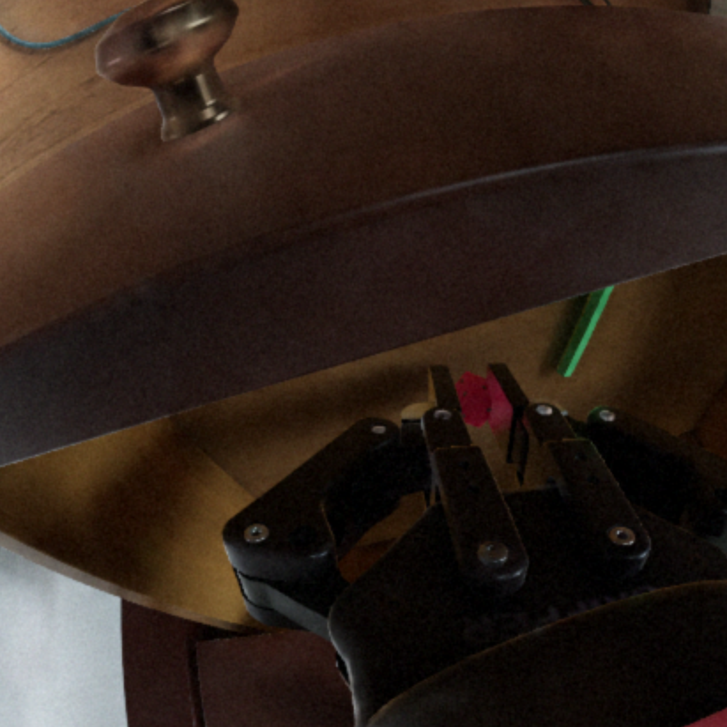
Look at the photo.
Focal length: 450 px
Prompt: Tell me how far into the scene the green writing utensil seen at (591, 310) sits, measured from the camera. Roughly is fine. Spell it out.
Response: Sixteen centimetres.

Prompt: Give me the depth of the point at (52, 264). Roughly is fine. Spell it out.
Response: Five centimetres.

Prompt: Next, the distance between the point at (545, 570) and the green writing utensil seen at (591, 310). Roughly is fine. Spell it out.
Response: Twelve centimetres.

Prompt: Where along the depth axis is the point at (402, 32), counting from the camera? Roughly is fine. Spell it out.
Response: Eight centimetres.

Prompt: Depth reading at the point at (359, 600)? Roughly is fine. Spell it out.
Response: Seven centimetres.

